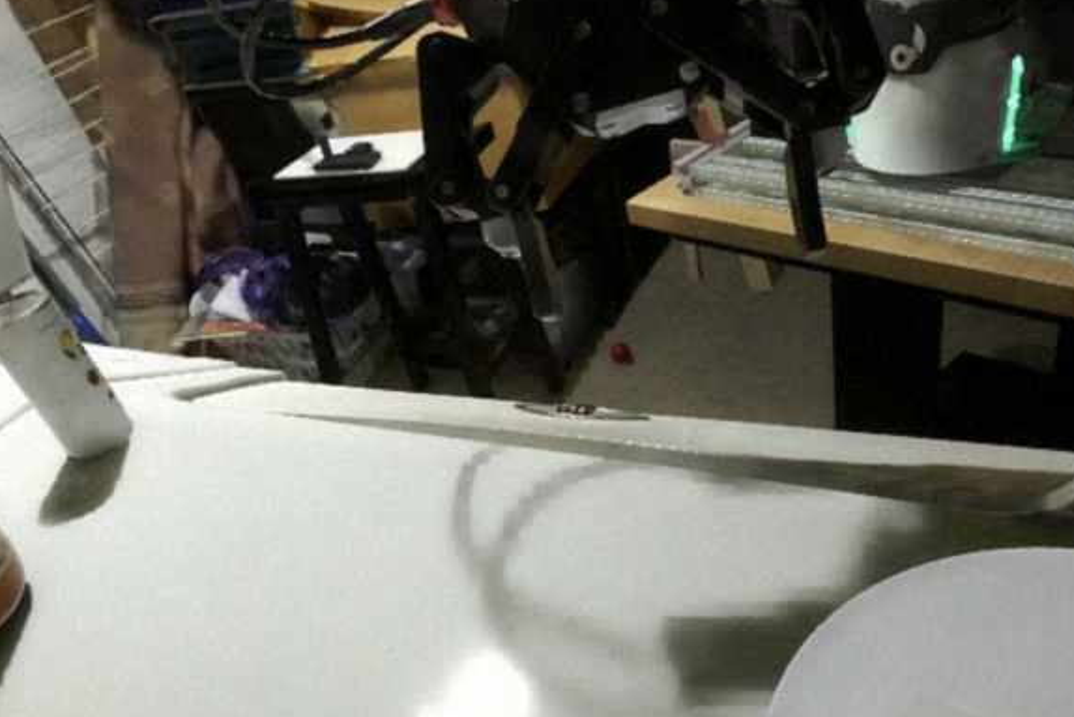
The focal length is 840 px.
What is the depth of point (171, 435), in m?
0.496
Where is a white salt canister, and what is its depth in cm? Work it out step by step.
Position in the image: (34, 321)
Edges: (25, 396), (85, 351)
Span in pixels = sqrt((85 - 25)**2 + (396 - 351)**2) = 75 px
True span ~ 4.0 cm
Distance = focal length * true span / span in pixels = 840 * 4.0 / 75 = 44.8 cm
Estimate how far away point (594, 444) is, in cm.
44.7
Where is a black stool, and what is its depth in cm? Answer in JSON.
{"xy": [266, 188], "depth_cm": 166.2}
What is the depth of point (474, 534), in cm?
37.2
